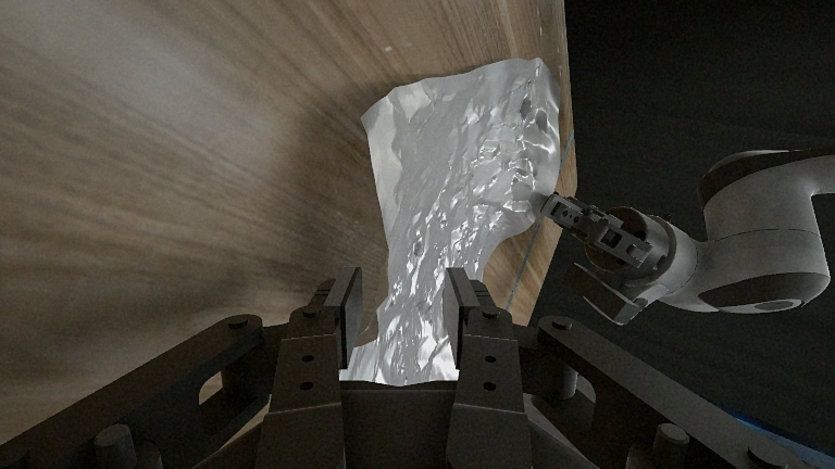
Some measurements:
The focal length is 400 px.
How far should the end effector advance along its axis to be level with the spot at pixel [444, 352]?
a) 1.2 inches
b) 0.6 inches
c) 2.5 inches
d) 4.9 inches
d)
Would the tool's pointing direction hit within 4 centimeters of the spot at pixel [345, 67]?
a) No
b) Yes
a)
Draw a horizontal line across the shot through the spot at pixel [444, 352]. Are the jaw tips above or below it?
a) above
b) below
a)
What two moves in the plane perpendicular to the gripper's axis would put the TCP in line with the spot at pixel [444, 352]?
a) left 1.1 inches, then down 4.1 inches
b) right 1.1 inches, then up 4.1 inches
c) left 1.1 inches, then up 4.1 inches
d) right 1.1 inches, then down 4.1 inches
d)
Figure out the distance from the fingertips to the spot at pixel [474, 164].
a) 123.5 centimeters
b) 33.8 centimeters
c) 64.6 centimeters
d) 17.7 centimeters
d)
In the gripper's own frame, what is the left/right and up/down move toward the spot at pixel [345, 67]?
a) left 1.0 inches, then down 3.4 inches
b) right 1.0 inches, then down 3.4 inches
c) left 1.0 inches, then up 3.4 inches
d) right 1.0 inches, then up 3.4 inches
c)
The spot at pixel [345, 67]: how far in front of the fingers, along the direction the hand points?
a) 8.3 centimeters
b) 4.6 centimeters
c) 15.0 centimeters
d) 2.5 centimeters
b)
